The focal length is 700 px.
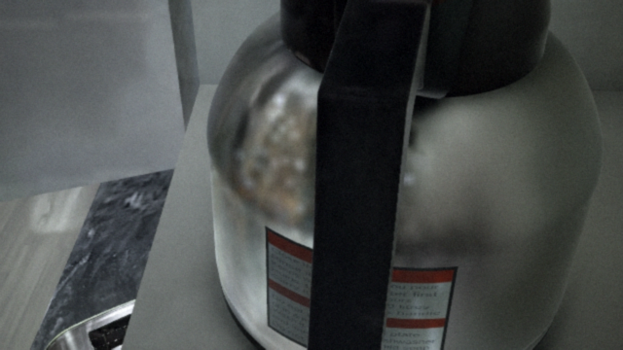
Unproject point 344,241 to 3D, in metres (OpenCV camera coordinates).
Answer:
(0.009, 0.018, 0.187)

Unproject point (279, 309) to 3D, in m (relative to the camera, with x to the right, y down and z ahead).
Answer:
(-0.012, 0.052, 0.272)

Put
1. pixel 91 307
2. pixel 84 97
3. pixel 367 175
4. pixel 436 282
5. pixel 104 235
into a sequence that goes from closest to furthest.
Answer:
pixel 367 175 < pixel 436 282 < pixel 84 97 < pixel 91 307 < pixel 104 235

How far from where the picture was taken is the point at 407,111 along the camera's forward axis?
169mm

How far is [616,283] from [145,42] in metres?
0.313

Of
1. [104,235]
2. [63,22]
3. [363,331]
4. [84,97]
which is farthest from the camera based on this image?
[104,235]

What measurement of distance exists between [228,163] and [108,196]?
99.8 centimetres

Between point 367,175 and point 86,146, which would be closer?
point 367,175

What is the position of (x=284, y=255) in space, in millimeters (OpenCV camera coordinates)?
(-10, 29, 253)

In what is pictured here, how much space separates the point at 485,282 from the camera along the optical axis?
0.246 meters

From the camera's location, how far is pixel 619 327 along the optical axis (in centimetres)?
31.6

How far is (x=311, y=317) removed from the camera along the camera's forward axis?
0.202 m

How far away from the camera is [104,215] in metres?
1.169

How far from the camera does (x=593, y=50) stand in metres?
0.459

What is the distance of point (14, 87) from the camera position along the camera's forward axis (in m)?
0.445

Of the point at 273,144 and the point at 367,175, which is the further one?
the point at 273,144

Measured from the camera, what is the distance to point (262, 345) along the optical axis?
29.8 cm

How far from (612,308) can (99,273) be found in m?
0.875

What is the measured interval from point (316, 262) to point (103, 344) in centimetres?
65.2

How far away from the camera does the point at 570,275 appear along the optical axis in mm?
341

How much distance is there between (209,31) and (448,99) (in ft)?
0.855

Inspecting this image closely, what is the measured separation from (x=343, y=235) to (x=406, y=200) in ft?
0.156

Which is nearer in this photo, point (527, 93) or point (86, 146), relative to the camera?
point (527, 93)
